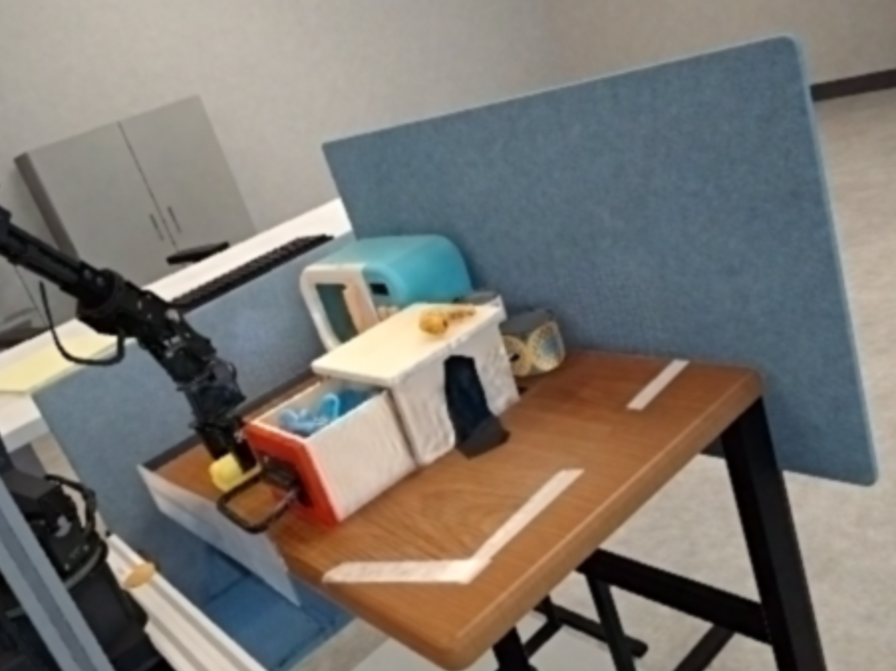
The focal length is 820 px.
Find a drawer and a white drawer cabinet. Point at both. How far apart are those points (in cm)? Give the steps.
Drawer: pixel (372, 439), depth ~ 74.1 cm
White drawer cabinet: pixel (463, 407), depth ~ 78.9 cm
Difference across the image ~ 8.8 cm
Depth difference = 78.9 - 74.1 = 4.8 cm
Straight-line distance = sqrt(difference across the image**2 + depth difference**2) = sqrt(8.8**2 + 4.8**2) = 10.0 cm
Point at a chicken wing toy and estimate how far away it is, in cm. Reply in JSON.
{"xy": [430, 320], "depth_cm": 77.0}
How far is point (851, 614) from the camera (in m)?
1.29
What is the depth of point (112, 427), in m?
1.01
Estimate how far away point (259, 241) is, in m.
2.07
